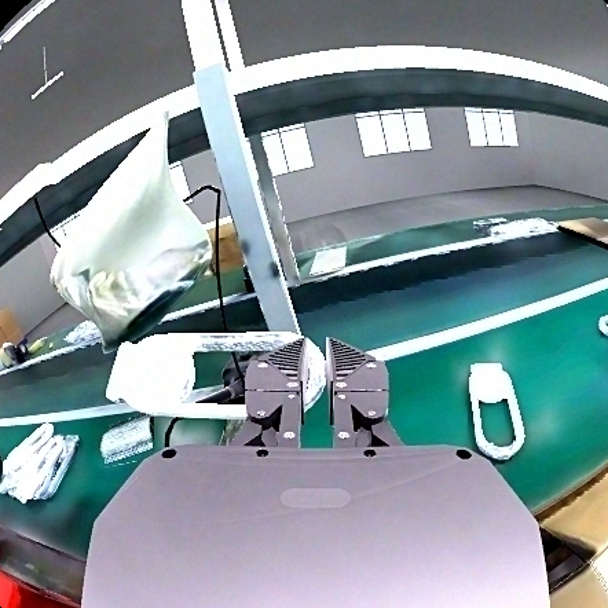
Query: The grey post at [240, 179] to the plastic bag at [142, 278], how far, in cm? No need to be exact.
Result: 19 cm
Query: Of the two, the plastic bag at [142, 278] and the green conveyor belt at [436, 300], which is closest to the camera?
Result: the plastic bag
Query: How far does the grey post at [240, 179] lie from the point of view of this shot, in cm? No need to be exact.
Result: 36 cm
